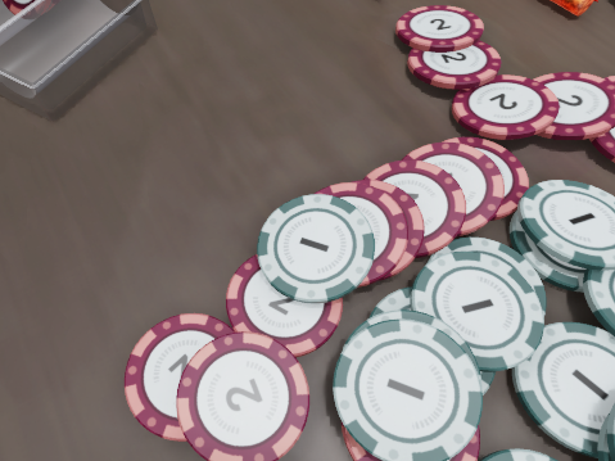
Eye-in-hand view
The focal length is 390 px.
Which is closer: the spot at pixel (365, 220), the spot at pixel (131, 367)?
The spot at pixel (131, 367)
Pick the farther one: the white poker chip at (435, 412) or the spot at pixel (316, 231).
The spot at pixel (316, 231)
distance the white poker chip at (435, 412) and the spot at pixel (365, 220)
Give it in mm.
63mm
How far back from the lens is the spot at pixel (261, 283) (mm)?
132mm
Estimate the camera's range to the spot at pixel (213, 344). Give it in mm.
115mm
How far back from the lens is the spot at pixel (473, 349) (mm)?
118mm
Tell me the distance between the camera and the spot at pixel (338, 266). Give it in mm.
129mm
